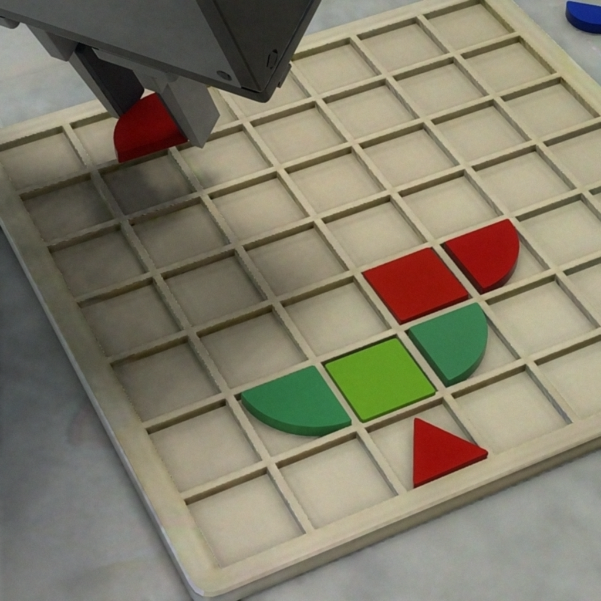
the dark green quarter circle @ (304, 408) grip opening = 2.3 cm
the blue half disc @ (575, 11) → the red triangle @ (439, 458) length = 23.4 cm
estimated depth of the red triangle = 44.2 cm
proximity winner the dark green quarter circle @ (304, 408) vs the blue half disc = the dark green quarter circle
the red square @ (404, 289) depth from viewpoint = 49.1 cm
